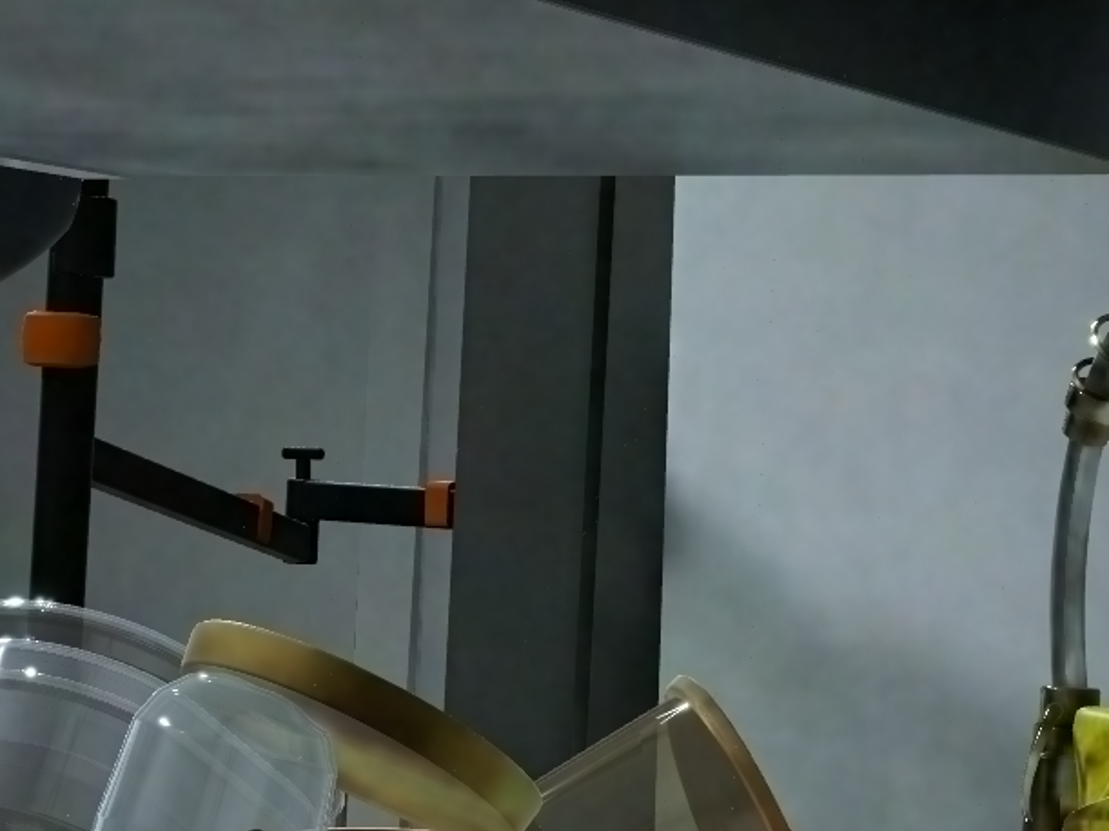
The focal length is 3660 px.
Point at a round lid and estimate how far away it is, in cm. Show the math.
Pixel: (385, 773)
Opposite edges: (188, 644), (529, 822)
Span in pixels = sqrt((529 - 188)**2 + (822 - 644)**2) = 385 px
True span ~ 10.2 cm
Distance from the camera = focal length * true span / span in pixels = 3660 * 10.2 / 385 = 97.0 cm
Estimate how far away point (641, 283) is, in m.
2.049
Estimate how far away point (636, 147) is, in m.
0.883
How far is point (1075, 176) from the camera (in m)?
1.859
